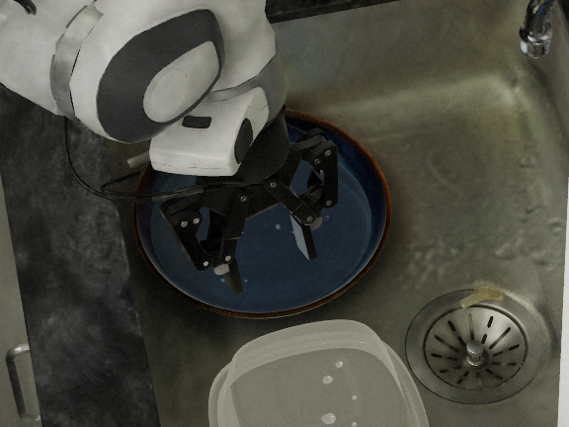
**Question:** How far from the camera would you say the spot at [361, 298] is? A rough figure will do.
**Answer:** 7 ft.

**Question:** How far from the camera would you say the sink strainer at [491, 359] is? A rough figure will do.
**Answer:** 7 ft.

**Question:** How far from the camera would you say the spot at [453, 424] is? A rough figure will do.
**Answer:** 7 ft.

**Question:** How far from the camera would you say the spot at [209, 387] is? A rough figure will do.
**Answer:** 7 ft.

**Question:** How far from the camera would you say the spot at [373, 214] is? A rough figure will do.
**Answer:** 7 ft.

